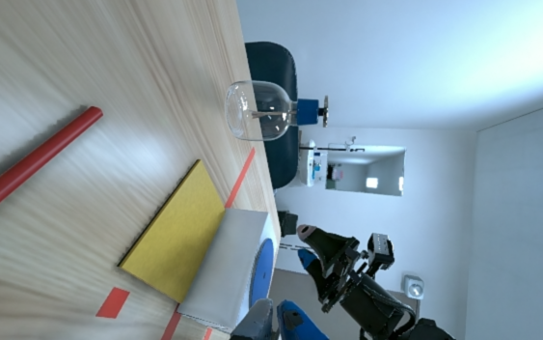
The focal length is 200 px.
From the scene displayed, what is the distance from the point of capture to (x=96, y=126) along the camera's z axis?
144 millimetres

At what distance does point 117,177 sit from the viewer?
16.0 centimetres

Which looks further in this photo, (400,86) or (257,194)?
(400,86)

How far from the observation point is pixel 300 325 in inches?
3.00

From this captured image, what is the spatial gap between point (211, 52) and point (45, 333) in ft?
1.00

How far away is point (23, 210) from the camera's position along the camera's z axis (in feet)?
0.36

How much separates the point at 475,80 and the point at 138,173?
76.44 inches

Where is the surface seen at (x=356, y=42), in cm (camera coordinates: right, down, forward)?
(45.7, -68.5, 108.5)

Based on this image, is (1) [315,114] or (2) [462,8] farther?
(2) [462,8]

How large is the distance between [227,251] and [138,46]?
25.2 cm

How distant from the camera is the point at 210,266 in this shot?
0.27 meters

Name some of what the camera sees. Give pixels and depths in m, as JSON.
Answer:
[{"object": "slab", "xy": [157, 247], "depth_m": 0.196}, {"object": "blue stopper", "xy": [308, 111], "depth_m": 0.296}, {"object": "white box", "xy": [221, 270], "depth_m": 0.264}, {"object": "clear glass container", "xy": [247, 116], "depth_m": 0.293}, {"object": "disc", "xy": [257, 279], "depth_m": 0.273}]

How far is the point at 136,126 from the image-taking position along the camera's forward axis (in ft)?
0.57

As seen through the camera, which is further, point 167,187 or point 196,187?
point 196,187

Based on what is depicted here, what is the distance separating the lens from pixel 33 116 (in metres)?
0.11

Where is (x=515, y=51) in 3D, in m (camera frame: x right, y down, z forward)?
(1.265, -0.611, 1.027)

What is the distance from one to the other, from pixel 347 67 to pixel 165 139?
4.618 ft

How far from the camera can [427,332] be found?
0.21 m
